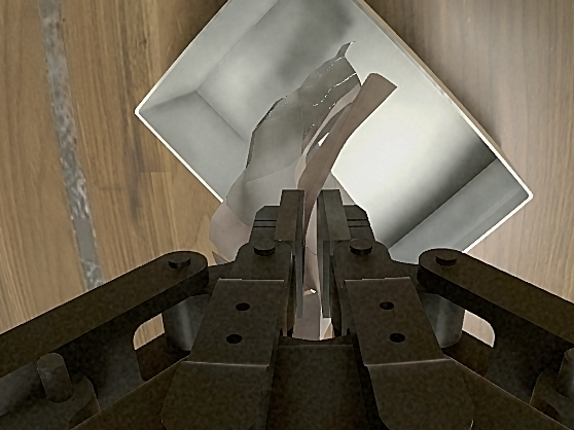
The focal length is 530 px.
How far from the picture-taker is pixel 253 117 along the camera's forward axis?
31.4 centimetres

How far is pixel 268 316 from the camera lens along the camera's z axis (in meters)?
0.085

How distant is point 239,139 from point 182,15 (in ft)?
0.276

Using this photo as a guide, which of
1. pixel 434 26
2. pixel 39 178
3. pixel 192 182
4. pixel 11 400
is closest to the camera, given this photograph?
pixel 11 400

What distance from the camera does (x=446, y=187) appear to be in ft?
0.995

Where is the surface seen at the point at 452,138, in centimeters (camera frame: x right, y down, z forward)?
(9.5, -4.4, 29.2)

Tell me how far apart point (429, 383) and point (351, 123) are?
0.083m

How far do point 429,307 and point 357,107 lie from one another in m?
0.056

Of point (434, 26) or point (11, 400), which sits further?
point (434, 26)

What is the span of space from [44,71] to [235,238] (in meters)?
0.224

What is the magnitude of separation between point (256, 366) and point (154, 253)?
0.310 meters

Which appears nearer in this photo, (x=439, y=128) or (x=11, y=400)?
(x=11, y=400)

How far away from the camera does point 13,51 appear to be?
13.24 inches

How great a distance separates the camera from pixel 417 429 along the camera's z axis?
0.057 m

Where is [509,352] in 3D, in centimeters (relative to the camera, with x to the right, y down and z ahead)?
(4.2, 2.7, 9.2)

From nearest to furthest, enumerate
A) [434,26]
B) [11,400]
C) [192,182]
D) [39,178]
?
[11,400] → [434,26] → [192,182] → [39,178]

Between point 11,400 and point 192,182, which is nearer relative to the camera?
point 11,400

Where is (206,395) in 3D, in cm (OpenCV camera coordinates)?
(-1.0, 2.3, 6.4)

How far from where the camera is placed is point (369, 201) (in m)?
0.317

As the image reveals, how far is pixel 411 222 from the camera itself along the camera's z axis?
12.43 inches

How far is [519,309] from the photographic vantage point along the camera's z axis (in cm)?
9.1

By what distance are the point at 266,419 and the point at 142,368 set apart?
0.047 metres

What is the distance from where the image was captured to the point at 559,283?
0.311m
